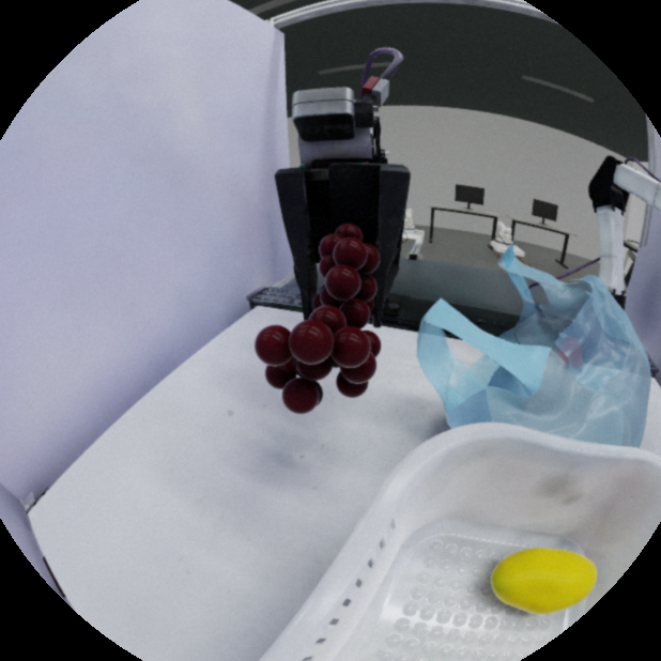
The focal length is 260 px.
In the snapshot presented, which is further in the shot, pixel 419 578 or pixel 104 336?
pixel 104 336

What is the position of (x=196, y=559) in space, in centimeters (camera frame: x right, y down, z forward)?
(-13.7, 23.4, 17.0)

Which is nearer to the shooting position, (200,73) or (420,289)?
(200,73)

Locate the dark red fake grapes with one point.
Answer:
(337, 347)

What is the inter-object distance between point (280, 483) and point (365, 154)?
337 mm

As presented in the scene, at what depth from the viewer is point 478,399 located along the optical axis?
247 millimetres

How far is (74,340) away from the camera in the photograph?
0.925 feet

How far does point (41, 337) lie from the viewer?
22.2 cm

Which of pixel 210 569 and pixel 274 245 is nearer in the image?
pixel 210 569

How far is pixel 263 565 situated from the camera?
6.94 inches

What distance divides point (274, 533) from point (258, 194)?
0.762 meters

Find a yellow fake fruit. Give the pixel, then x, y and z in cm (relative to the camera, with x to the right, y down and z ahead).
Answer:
(519, 560), at (15.7, 19.3, 11.6)

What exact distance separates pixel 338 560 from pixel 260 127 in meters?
0.870

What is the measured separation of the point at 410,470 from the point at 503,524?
177mm

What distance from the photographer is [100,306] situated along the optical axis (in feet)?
1.062

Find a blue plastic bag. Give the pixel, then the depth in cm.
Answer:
[503,387], 22.7 cm

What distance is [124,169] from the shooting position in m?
0.296

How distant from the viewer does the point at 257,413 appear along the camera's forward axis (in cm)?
35.6

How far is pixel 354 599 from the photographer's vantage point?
3.13 inches

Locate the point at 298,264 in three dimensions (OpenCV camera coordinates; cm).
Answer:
(-2.4, -5.0, 19.4)
